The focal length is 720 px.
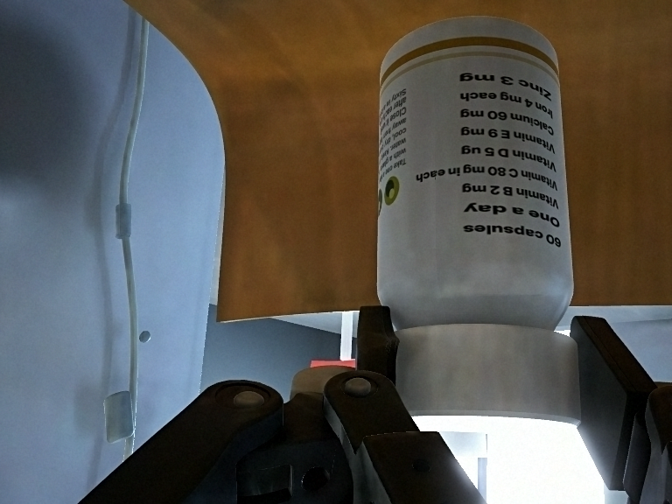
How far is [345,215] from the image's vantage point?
376 millimetres

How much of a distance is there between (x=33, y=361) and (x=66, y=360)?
33mm

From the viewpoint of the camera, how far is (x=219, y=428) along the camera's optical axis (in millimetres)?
109

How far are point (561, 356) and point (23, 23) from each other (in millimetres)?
694

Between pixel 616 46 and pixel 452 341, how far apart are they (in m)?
0.225

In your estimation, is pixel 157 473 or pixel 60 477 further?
pixel 60 477

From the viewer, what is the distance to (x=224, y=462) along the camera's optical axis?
0.343 feet

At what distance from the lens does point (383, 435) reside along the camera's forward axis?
10.1cm

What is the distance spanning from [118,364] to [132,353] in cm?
2.7

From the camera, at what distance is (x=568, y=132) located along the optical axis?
0.331 m

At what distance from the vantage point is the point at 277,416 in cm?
11.6

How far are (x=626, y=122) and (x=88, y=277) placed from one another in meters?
0.556

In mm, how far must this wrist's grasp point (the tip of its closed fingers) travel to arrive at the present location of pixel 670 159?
190

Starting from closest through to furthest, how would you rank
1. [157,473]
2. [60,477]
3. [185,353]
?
[157,473], [60,477], [185,353]

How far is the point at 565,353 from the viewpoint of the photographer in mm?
148

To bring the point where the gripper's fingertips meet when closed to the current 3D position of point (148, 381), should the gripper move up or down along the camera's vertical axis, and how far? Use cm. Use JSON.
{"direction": "down", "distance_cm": 11.4}

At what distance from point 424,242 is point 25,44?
2.165 ft

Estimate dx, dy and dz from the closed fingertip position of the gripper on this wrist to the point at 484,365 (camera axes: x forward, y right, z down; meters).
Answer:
(-0.030, -0.003, -0.001)

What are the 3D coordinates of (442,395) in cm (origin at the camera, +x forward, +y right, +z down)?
(14.2, 2.1, 2.8)

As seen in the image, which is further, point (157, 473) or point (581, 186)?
point (581, 186)

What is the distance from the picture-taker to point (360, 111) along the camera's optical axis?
0.374 metres

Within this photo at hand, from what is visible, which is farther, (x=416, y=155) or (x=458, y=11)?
(x=458, y=11)

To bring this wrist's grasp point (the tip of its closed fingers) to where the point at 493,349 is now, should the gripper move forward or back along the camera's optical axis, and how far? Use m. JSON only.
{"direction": "back", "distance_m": 0.030}

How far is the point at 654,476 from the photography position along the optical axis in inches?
4.38

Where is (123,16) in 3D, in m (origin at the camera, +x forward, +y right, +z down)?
(0.793, -0.232, -0.258)

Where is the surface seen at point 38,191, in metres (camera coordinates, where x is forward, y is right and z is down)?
(0.690, -0.284, -0.058)

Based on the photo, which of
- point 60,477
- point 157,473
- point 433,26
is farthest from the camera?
point 60,477
